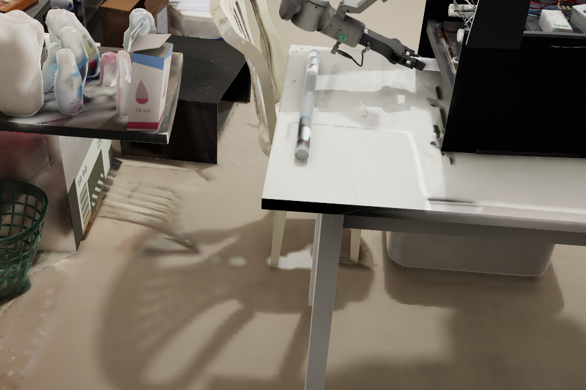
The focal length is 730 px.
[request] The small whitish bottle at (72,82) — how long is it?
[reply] 11 cm
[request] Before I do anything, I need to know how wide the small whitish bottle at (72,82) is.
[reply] 4 cm
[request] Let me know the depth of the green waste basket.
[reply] 207 cm
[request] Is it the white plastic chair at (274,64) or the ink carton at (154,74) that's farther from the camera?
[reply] the white plastic chair
